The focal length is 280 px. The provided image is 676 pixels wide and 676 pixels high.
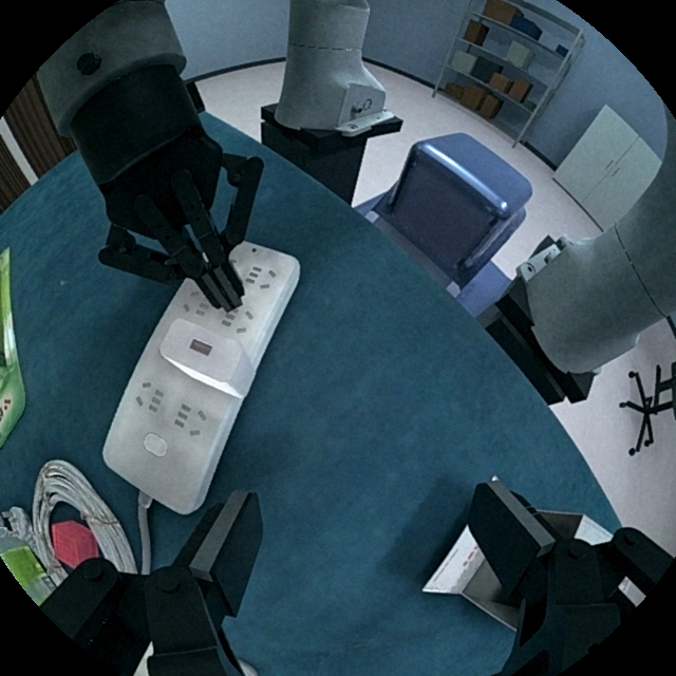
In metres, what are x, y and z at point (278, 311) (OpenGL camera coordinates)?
(-0.048, 0.022, -0.220)

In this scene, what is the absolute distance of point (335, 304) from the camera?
25.8 cm

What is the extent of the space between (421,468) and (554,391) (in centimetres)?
20.6

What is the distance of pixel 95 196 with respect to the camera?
0.911 ft

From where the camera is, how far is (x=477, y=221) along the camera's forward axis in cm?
37.7

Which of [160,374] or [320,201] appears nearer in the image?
[160,374]

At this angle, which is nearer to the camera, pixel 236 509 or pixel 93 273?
pixel 236 509

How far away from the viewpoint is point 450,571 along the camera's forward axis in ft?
0.494

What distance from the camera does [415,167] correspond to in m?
0.395

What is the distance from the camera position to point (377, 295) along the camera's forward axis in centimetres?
26.8

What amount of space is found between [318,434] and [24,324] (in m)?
0.404

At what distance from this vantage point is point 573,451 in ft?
0.764

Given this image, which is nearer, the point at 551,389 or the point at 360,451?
the point at 360,451

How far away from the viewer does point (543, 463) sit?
22.4cm

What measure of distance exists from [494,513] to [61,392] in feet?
1.161

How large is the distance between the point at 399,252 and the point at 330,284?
0.092 meters

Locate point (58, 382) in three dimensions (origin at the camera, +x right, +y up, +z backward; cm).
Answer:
(-29.5, -4.7, -18.4)
